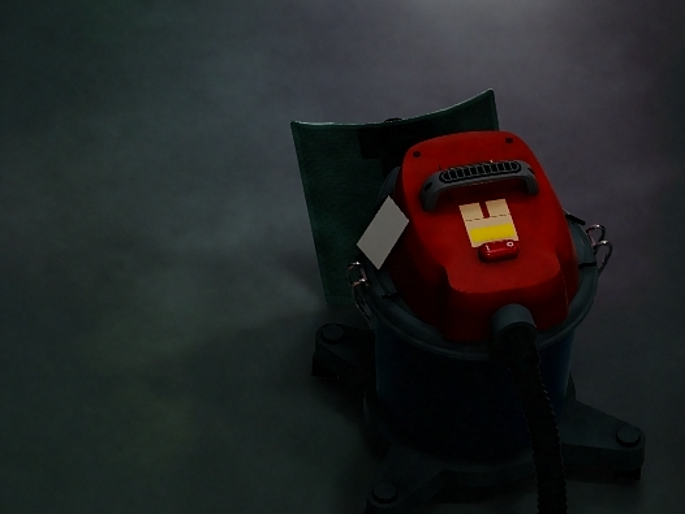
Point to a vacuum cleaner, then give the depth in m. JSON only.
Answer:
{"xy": [429, 259], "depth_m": 3.722}

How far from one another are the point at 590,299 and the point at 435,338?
209mm

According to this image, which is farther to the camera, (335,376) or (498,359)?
(335,376)

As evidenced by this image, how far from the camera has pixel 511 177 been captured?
374.8 cm

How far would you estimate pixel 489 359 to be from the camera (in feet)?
12.285

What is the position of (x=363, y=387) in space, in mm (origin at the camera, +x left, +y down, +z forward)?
(-28, 170, 4040)

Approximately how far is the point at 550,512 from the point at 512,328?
223mm

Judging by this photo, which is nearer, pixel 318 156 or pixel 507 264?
pixel 507 264

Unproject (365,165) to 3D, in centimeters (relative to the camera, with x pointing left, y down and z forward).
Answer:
(-2.9, -11.7, 396.7)

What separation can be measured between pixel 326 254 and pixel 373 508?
41.7 cm

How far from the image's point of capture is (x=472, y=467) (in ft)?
12.835

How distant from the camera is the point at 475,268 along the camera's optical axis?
12.155 feet

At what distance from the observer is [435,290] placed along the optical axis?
3.720m

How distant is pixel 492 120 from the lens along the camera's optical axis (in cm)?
395.4

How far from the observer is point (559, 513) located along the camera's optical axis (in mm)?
3638

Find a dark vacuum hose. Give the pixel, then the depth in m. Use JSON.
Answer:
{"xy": [552, 478], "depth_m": 3.632}

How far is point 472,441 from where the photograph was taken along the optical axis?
3888 millimetres

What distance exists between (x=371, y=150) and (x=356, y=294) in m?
0.208
